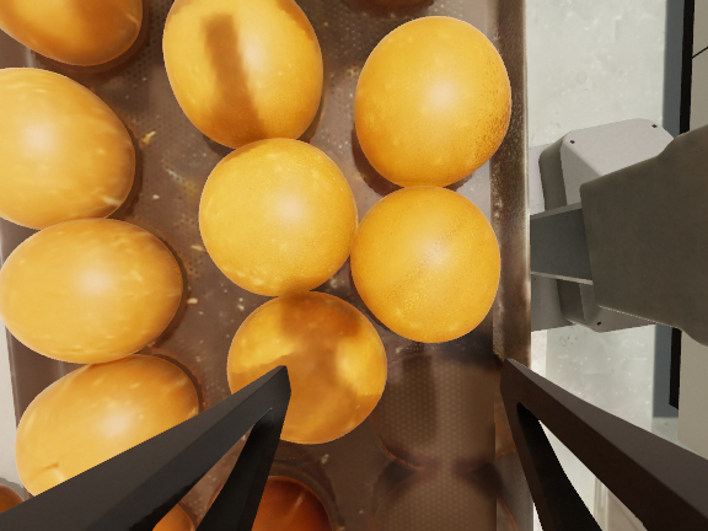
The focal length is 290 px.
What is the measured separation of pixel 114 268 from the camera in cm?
19.4

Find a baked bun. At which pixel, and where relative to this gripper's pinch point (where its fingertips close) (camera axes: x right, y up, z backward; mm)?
(268,219), offset (-60, 67, -54)

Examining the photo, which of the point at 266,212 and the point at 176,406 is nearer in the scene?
the point at 266,212

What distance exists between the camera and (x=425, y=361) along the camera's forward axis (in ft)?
0.706

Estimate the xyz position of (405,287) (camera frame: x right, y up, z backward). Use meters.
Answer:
(0.030, -0.012, -0.152)

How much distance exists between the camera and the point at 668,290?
233mm

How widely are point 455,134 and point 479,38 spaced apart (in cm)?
5.3

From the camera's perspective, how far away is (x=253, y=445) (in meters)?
0.096

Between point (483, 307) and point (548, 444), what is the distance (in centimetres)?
8.5

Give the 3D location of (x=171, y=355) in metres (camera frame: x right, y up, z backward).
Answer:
(-0.142, -0.072, -0.251)

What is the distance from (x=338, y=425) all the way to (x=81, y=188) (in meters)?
0.221

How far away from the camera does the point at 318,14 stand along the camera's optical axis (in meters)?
0.215

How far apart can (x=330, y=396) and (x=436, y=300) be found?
0.080 meters

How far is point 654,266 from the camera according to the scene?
0.243 meters

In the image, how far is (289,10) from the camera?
0.170 meters

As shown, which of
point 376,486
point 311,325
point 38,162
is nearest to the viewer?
point 311,325

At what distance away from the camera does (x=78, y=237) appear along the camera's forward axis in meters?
0.195

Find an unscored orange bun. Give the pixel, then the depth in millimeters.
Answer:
(409, 250), 149 millimeters

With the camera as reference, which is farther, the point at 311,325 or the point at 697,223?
the point at 697,223
